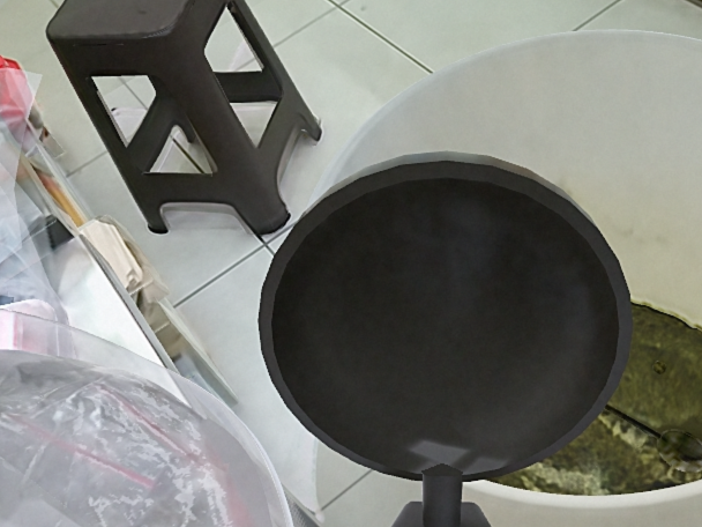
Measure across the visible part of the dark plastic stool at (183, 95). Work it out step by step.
Real size: about 40.1 cm
Endpoints: (104, 143), (270, 43)
Size in pixels = sqrt((270 - 104)^2 + (143 - 43)^2) = 194 px
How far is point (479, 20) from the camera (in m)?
1.88
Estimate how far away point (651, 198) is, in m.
0.59
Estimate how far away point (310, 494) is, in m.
1.28
